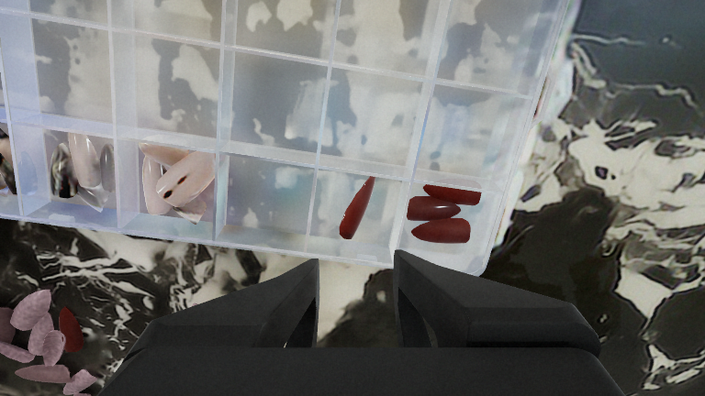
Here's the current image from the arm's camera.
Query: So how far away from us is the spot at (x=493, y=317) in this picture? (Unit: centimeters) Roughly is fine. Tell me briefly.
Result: The depth is 6cm.
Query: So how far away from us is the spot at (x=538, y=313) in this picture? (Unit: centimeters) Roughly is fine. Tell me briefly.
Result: The depth is 6cm.
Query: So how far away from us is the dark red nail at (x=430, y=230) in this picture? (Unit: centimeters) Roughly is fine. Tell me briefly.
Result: The depth is 16cm.
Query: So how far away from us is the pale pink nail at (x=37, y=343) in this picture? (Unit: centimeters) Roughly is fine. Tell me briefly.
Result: The depth is 18cm.
